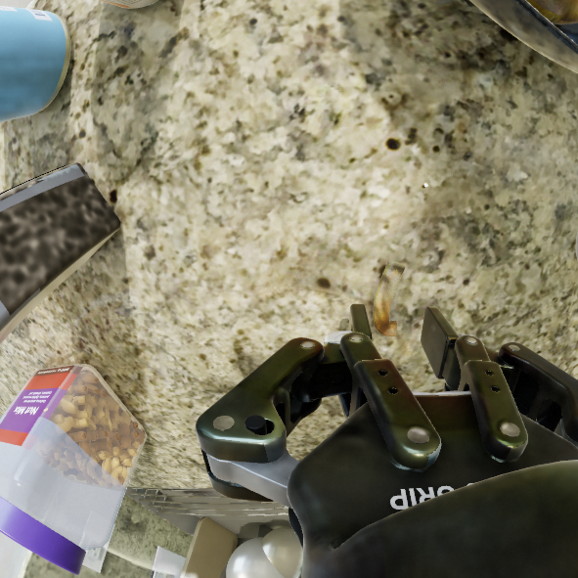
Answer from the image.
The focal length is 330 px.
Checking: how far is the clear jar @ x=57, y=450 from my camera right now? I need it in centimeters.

approximately 18.5 cm

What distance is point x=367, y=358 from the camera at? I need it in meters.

approximately 0.106 m

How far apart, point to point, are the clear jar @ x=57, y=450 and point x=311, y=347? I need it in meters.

approximately 0.219 m

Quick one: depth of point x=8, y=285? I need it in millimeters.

approximately 103 mm

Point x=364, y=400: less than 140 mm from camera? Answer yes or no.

yes

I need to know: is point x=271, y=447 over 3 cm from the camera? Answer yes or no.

yes

